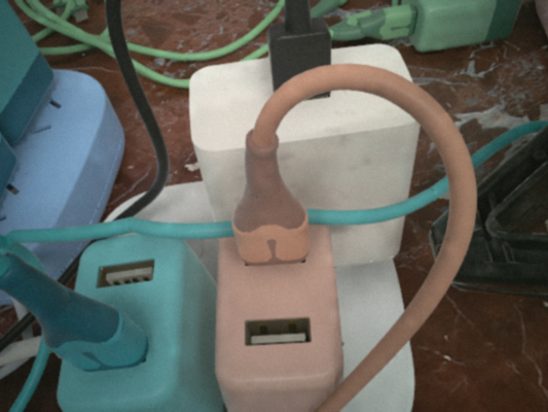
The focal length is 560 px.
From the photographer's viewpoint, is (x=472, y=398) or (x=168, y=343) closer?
(x=168, y=343)

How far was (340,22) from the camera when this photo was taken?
27.3 centimetres

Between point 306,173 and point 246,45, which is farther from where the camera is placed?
point 246,45

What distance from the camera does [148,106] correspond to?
133mm

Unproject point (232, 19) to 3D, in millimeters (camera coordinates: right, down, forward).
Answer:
(-22, -98, 295)

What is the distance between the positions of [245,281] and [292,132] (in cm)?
3.5

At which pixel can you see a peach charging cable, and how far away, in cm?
[324,76], 7.4 cm

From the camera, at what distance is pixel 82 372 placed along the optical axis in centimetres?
11.3

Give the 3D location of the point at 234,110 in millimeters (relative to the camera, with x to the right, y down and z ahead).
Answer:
(-9, -22, 133)

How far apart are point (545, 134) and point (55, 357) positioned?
17.0cm

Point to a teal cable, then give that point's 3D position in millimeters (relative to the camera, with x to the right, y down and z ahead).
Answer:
(30,283), at (-36, 11, 84)

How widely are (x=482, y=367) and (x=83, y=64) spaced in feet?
0.757

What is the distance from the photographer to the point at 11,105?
0.204 metres

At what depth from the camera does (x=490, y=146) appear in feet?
0.526

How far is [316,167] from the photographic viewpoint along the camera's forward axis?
0.435 feet

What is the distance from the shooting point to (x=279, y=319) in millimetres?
114

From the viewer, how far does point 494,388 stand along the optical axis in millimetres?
176

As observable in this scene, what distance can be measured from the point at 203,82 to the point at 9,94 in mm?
99

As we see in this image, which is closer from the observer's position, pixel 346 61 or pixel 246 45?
pixel 346 61
